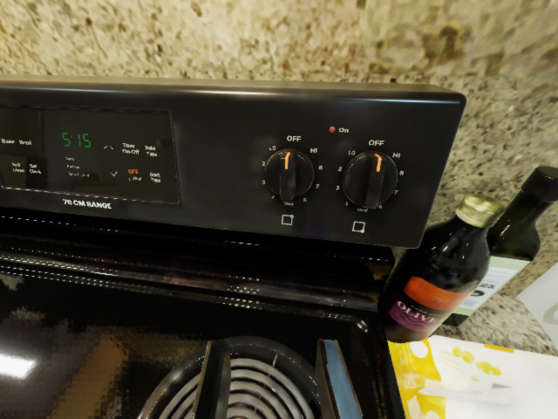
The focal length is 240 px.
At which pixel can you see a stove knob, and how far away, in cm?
(287, 180), 20.6 cm

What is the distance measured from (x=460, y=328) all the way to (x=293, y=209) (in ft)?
1.233

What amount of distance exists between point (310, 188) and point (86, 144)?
24.5cm

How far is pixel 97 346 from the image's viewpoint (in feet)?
0.979

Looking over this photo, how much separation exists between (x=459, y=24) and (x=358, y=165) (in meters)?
0.163

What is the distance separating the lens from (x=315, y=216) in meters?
0.248

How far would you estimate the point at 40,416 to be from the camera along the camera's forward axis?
9.52 inches

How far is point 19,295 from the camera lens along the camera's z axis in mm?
347

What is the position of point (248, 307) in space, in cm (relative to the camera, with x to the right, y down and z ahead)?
(-4.7, 14.8, 35.3)

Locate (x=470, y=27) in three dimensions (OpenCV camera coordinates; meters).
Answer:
(0.175, -0.168, 0.229)

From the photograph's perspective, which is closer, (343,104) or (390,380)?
(343,104)

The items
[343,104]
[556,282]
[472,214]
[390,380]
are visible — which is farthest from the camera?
[556,282]

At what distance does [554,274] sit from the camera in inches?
17.21

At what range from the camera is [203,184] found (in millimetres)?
245

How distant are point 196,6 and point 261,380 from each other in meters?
0.410

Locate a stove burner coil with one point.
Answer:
[242,414]

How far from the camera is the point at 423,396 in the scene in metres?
0.301

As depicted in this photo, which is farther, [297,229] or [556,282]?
[556,282]

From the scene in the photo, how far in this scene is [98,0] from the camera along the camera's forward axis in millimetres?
235
